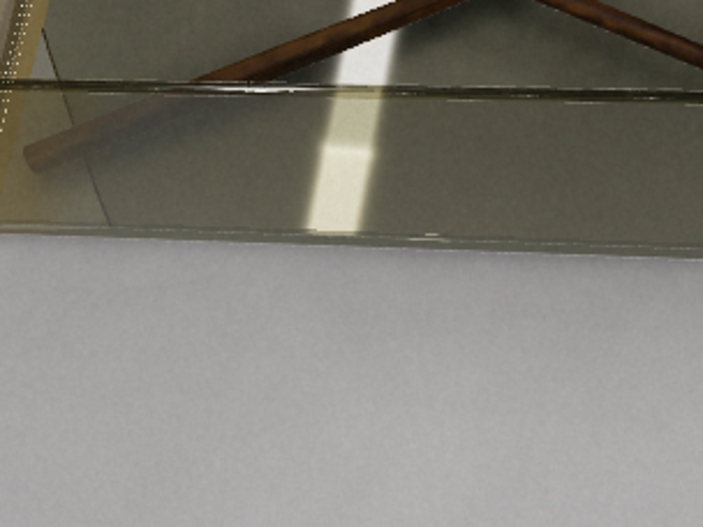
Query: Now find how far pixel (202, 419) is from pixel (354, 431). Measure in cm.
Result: 3.7 cm.
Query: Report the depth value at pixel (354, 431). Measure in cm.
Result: 37.5 cm.
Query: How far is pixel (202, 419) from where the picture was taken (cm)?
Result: 38.3 cm.
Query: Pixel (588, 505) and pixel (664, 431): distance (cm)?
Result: 2.4 cm.
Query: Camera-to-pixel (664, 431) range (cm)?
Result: 36.3 cm.
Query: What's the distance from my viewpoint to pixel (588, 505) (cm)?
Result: 35.8 cm.
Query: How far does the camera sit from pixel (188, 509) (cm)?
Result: 37.3 cm.
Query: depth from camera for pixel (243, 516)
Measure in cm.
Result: 37.0 cm.
